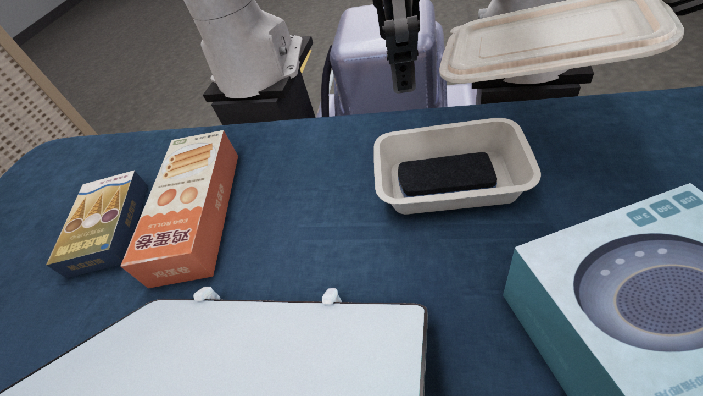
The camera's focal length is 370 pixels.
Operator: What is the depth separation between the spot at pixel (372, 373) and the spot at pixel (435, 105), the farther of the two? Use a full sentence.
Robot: The difference in camera distance, the spot at pixel (435, 105) minus the spot at pixel (372, 373), is 53.1cm.
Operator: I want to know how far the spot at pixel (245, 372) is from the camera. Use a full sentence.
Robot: From where the picture was taken, the spot at pixel (245, 372) is about 26.8cm away.
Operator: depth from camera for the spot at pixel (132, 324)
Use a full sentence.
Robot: Relative to the camera, the spot at pixel (132, 324) sits at a depth of 35.7cm.
